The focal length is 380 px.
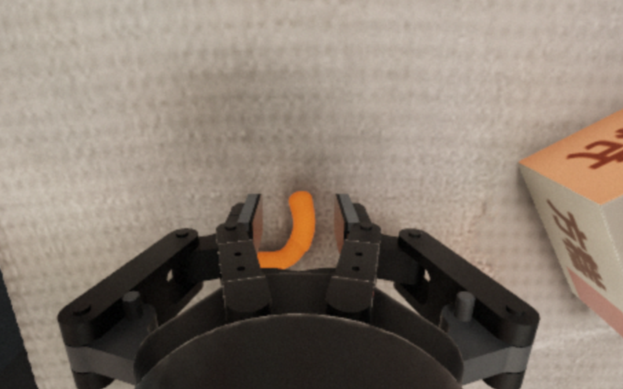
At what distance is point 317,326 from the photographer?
0.209 feet

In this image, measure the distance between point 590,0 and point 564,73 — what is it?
0.03m

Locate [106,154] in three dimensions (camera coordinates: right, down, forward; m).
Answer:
(-0.113, -0.022, 0.204)

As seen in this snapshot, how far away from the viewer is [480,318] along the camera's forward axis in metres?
0.11

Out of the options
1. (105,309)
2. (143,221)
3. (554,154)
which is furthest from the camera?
(143,221)

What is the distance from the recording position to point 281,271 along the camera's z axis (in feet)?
0.42

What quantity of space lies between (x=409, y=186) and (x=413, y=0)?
95 mm

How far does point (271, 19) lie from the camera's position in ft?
0.60

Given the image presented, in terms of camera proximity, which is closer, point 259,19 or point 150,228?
point 259,19

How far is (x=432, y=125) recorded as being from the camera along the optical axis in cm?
20.4

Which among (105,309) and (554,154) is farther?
(554,154)

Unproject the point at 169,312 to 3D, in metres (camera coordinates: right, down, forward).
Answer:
(-0.051, 0.042, 0.135)

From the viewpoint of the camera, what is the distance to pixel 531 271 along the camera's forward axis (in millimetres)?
239

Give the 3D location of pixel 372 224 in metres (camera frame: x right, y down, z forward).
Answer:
(0.024, 0.012, 0.154)

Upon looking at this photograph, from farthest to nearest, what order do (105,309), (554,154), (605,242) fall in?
(554,154) > (605,242) > (105,309)

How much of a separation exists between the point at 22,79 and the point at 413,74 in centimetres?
20.1

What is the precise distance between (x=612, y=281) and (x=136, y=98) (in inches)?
9.77

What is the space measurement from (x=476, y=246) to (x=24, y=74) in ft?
0.88

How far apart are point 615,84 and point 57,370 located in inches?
15.06

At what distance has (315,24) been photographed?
0.18 m

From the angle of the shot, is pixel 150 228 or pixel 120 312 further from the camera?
pixel 150 228

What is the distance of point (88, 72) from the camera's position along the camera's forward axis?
0.617 ft

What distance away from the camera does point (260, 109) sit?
7.78 inches
